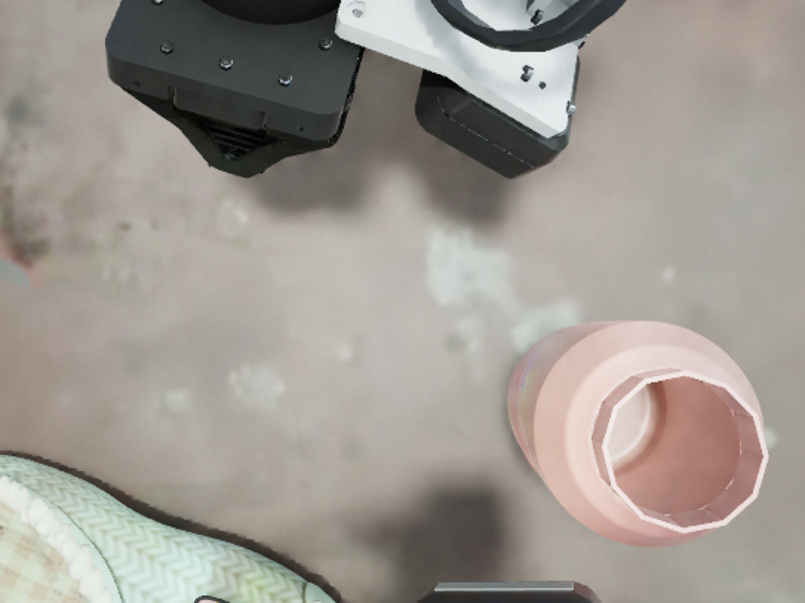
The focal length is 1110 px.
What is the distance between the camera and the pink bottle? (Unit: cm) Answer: 48.7
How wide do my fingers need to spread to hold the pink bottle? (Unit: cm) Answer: 7.6
